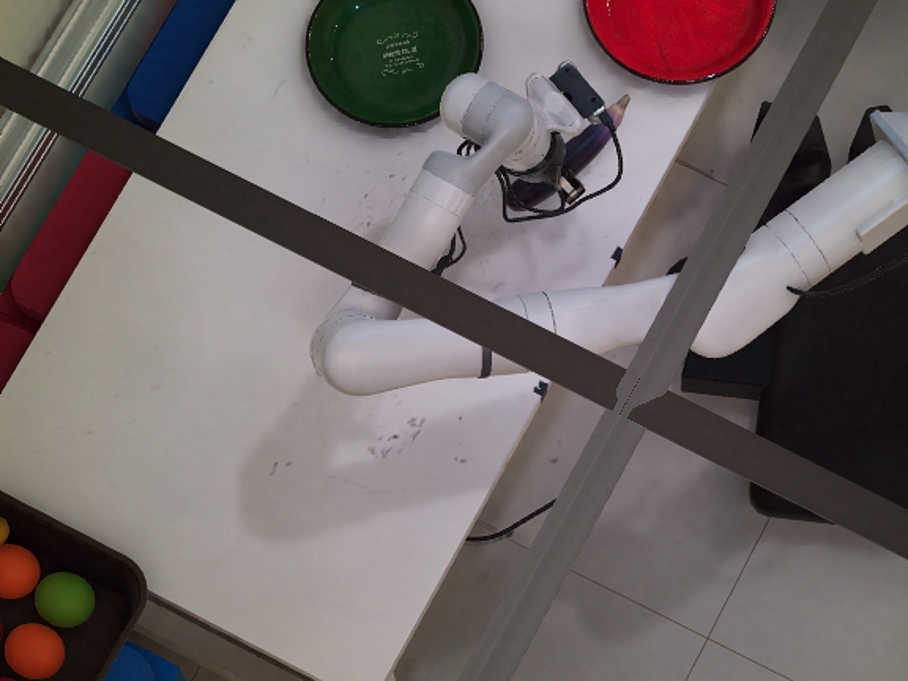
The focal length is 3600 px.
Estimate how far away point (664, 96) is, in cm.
459.1
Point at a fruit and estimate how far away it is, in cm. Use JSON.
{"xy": [63, 606], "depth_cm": 438.5}
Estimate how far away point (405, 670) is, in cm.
491.9
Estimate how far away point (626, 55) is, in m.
4.593
